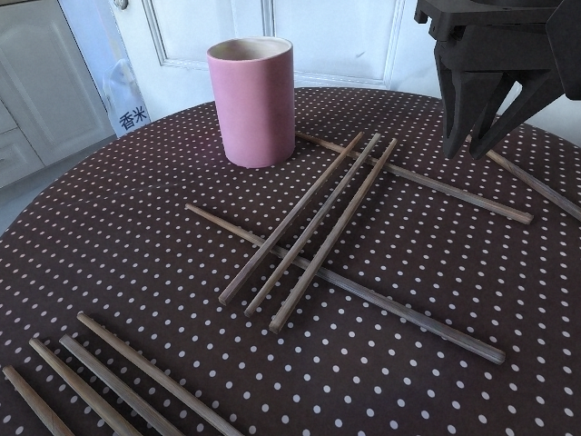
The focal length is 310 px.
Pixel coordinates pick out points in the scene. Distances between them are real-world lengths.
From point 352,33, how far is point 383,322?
53.1 centimetres

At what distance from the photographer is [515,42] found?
0.17m

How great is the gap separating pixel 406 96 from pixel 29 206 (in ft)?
1.59

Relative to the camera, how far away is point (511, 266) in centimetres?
23.3

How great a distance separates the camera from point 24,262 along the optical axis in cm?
24.2

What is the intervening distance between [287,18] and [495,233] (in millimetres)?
538

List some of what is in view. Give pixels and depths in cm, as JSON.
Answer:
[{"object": "pink cup", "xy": [248, 103], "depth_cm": 28.6}]

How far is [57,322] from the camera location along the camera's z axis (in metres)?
0.20

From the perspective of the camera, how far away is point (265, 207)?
0.29 metres

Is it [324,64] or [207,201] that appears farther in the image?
[324,64]

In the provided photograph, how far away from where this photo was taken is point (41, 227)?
0.27m

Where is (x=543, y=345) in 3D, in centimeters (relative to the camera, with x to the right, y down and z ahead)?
(14.8, 7.5, 19.2)

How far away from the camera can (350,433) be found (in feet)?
0.52

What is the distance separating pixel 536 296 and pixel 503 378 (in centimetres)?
7.0

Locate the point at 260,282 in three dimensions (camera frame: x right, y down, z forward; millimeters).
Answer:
(-22, 47, 226)

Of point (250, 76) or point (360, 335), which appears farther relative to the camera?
point (250, 76)

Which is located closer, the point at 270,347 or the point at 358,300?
the point at 270,347

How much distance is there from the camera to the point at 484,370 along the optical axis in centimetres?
18.0
